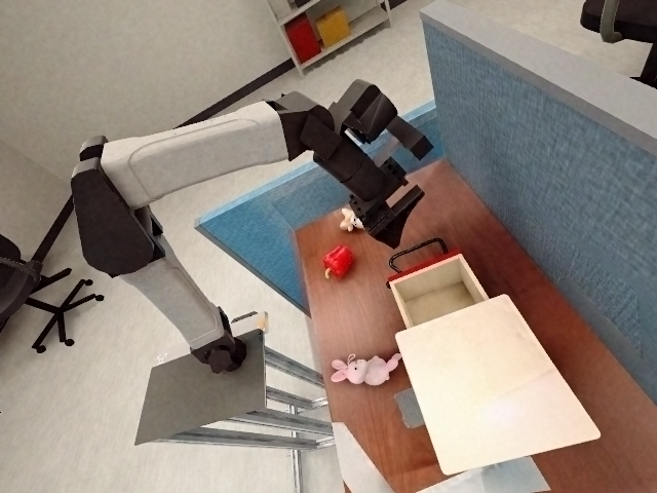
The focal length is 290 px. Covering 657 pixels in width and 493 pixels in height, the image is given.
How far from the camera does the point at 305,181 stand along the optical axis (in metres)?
0.70

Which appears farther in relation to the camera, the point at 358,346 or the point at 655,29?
the point at 655,29

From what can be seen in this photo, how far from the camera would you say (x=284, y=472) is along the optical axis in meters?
1.14

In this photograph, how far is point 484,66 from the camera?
35.8 cm

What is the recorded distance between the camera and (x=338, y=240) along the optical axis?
67.3 centimetres

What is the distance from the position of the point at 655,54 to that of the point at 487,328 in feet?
5.34

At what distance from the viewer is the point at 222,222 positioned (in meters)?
0.76

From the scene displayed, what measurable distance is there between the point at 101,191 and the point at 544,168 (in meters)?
0.46

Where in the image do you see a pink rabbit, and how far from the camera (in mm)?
(357, 370), 468 mm

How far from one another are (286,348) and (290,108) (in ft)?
4.25

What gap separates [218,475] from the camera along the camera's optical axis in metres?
1.25

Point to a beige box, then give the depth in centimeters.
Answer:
(510, 416), 30.2 centimeters

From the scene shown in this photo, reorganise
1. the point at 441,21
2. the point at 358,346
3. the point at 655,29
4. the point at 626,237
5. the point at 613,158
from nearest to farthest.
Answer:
the point at 613,158
the point at 626,237
the point at 441,21
the point at 358,346
the point at 655,29

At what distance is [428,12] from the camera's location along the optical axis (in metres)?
0.44

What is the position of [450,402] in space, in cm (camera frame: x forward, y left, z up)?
(33.0, -13.7, -17.5)

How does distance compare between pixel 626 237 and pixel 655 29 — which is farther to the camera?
pixel 655 29

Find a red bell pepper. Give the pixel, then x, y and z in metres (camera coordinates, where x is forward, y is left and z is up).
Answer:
[340,256], at (0.589, -0.024, -0.020)

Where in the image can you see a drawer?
[454, 275]

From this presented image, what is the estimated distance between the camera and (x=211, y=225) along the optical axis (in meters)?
0.76

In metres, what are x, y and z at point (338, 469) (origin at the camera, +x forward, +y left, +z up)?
(1.074, -0.036, -0.817)

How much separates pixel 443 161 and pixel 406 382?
47.8 centimetres
